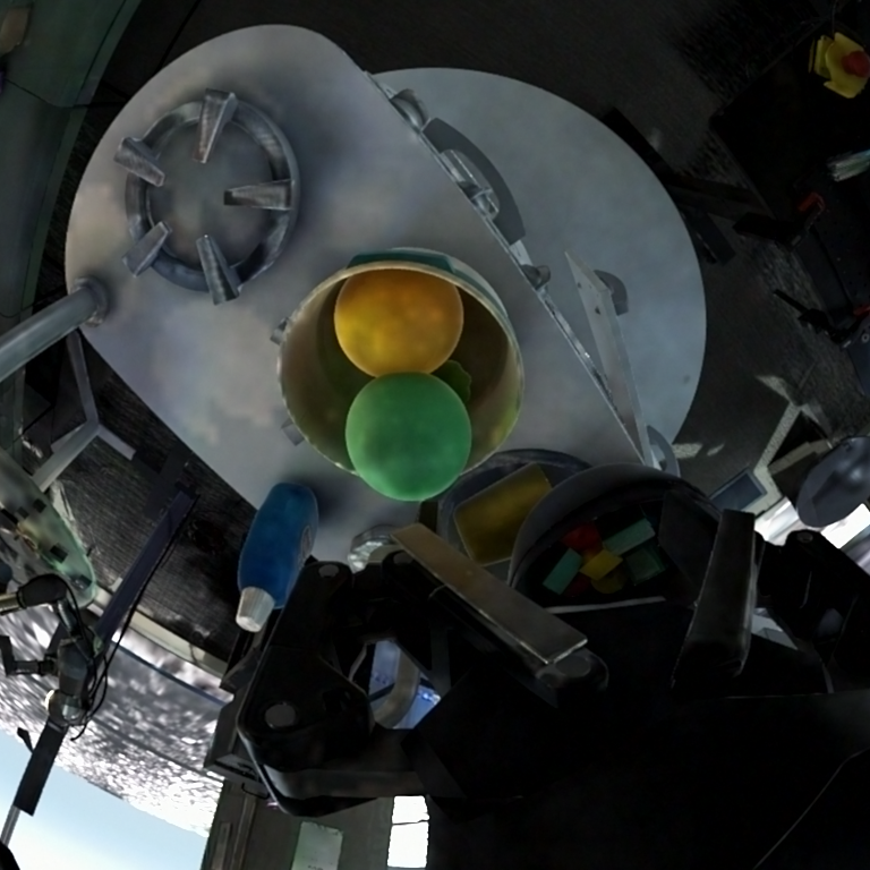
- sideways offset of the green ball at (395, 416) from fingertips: left by 0.062 meters
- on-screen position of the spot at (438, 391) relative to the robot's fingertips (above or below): above
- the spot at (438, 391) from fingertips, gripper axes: left by 0.044 meters / up by 0.034 meters / forward by 0.054 meters
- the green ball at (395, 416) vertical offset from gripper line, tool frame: up by 0.026 meters
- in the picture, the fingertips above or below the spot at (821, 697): above
